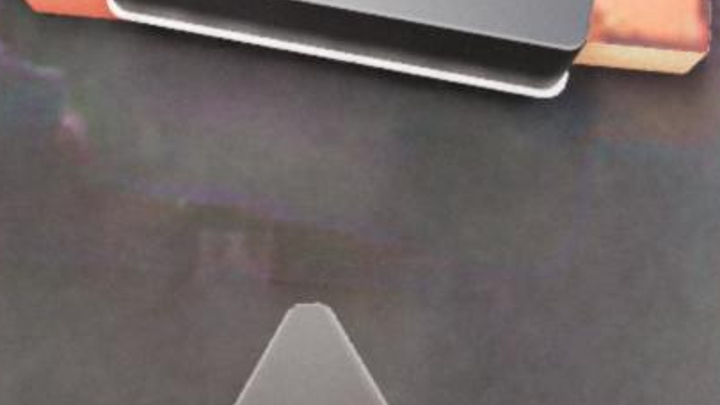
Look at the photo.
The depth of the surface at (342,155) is 9.3in.
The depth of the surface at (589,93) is 9.4in.
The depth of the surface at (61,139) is 9.3in.
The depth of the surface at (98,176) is 9.2in.
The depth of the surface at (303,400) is 3.4in.
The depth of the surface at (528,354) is 8.9in.
